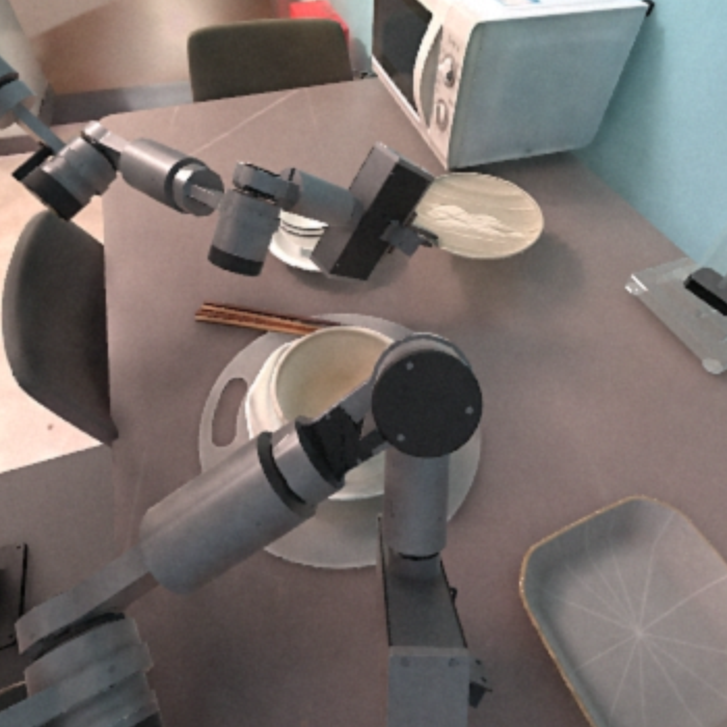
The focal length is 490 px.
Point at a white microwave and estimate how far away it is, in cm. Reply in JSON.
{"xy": [555, 50], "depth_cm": 78.8}
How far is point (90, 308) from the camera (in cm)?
73.1
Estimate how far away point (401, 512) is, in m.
0.312
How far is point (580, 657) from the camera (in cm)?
44.4
